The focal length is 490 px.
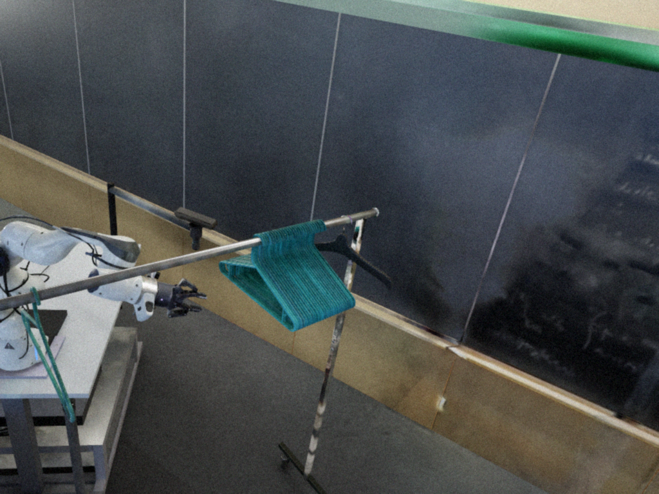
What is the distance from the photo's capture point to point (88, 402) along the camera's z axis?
234.9 centimetres

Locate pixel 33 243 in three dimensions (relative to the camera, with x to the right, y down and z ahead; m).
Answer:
(-0.888, -0.011, 1.463)

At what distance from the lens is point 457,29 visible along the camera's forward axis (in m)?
2.145

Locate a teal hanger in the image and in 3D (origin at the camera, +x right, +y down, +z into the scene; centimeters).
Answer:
(266, 308), at (-19.5, 18.9, 150.1)

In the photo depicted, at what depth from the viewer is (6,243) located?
148.0cm

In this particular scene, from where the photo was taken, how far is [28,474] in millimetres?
2146

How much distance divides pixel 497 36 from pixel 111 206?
1869 millimetres

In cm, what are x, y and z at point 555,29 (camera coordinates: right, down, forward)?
(90.8, -87.4, 195.6)

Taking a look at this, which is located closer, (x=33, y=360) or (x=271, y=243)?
(x=271, y=243)

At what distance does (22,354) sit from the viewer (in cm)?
191.2

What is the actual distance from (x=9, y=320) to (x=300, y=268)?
3.800ft

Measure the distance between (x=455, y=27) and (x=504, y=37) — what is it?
222 mm

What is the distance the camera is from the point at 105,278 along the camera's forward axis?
115.9cm

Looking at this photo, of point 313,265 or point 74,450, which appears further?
point 74,450

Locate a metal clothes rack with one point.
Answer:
(156, 266)

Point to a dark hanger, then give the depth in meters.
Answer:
[338,247], 1.722 meters

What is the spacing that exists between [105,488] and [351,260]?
1703 mm

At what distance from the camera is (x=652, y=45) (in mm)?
1817

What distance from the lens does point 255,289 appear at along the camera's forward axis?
1.589 metres

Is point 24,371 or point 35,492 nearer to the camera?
point 24,371
